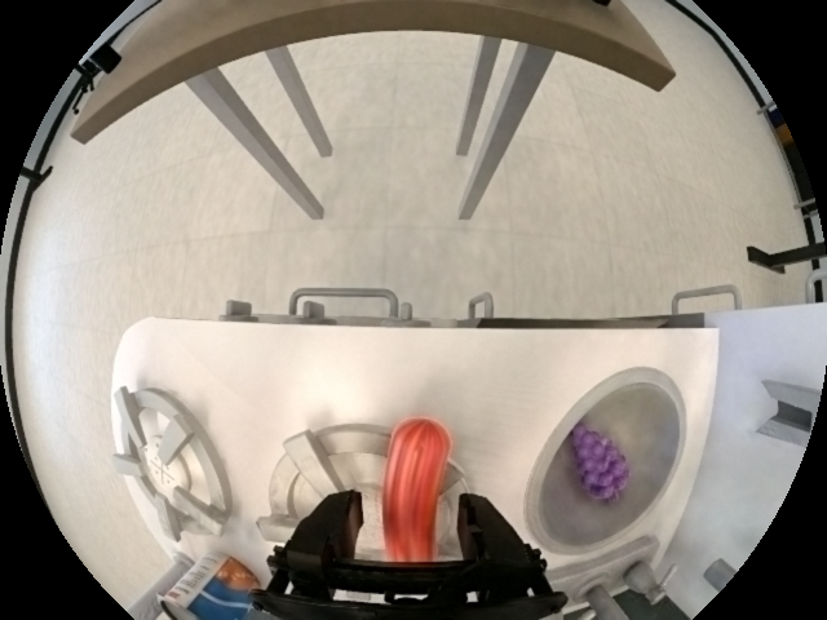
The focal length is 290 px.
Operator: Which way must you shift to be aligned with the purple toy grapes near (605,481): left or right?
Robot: I'm going with right.
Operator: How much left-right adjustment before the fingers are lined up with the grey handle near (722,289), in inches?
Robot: It's 13.0 in right.
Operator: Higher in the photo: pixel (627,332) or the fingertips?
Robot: Pixel (627,332) is higher in the photo.
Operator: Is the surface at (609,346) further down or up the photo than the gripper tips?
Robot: In the photo, the surface at (609,346) appears further up.
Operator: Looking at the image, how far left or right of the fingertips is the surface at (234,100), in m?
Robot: 0.225 m left.
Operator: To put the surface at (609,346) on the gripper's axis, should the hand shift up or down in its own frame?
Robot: It's up.
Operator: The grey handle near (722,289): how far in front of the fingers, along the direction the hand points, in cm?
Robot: Around 6.0 cm to go.
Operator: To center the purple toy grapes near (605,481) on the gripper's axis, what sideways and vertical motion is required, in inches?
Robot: Move 6.1 in right and 1.6 in down.
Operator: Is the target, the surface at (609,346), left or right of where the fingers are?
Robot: My answer: right.
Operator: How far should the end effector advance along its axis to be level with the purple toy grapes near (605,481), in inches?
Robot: That'd be 2.1 in.
